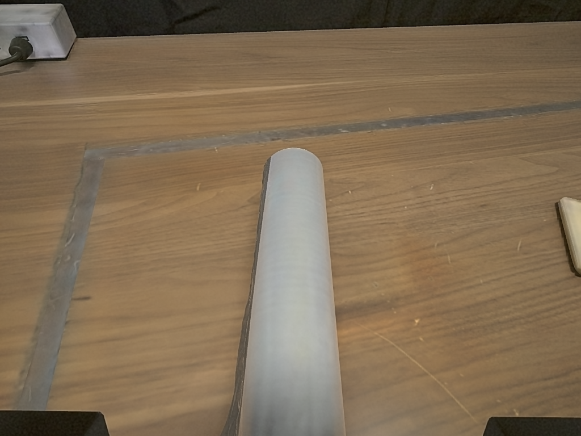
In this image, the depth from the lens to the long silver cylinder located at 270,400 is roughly 129 millimetres.
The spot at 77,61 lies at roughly 434 millimetres from the camera.
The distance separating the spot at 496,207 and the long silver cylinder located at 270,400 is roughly 282 millimetres.
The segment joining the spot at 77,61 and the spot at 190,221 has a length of 331 millimetres.
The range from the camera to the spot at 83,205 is 282 millimetres.
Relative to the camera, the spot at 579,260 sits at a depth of 261 millimetres.
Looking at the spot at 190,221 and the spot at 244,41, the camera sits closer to the spot at 190,221.
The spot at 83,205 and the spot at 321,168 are 209 millimetres apart.
